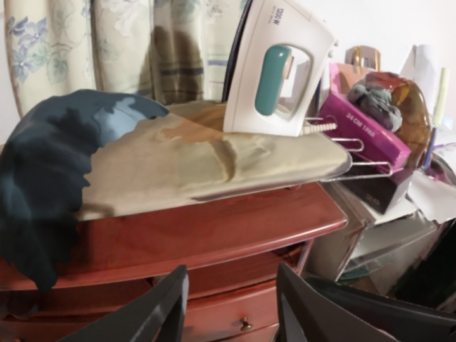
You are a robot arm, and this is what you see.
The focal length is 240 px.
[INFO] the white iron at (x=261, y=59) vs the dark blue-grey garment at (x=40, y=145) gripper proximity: the dark blue-grey garment
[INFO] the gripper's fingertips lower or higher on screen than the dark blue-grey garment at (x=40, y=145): lower
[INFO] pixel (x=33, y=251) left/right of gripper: left
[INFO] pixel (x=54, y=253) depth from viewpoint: 15cm
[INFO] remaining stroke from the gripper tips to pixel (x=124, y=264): 9cm
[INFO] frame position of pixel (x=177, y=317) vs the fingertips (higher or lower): lower
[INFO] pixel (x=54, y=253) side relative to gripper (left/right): left
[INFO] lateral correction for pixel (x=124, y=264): left
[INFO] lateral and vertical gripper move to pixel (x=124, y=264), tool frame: 12cm to the left / 8cm down
